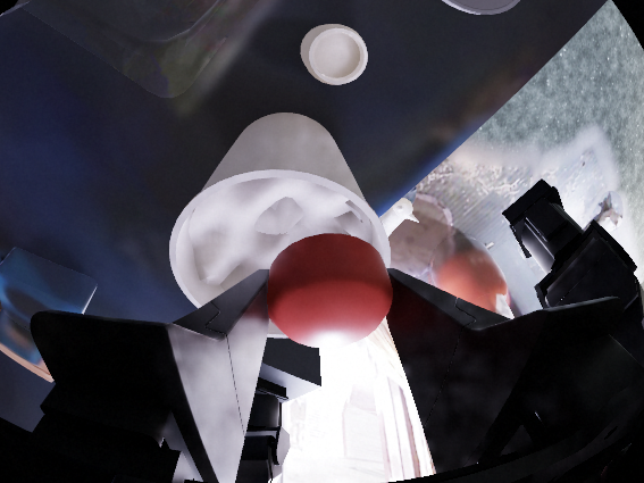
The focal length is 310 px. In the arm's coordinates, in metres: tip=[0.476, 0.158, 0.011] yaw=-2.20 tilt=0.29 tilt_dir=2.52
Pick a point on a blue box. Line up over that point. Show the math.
Blue box: pixel (72, 290)
Spot straight below the gripper: (314, 205)
Gap right in the picture ≈ -0.290 m
Gap up in the picture ≈ -0.166 m
Picture right, in the arm's axes = (cos(yaw), sin(yaw)) = (cos(-2.20), sin(-2.20)) = (-0.589, -0.808)
Picture up, in the arm's axes = (-sin(yaw), cos(yaw)) = (0.808, -0.589)
Move = gap right × picture right + gap up × picture up = -0.290 × (-0.589, -0.808) + (-0.166) × (0.808, -0.589) = (0.037, 0.332) m
Goal = tip + move = (0.476, 0.158) + (0.037, 0.332) = (0.513, 0.490) m
Length of the move = √(0.037² + 0.332²) = 0.334 m
Lined up before moving (within 0.02 m)? 0.334 ≥ 0.02, so no
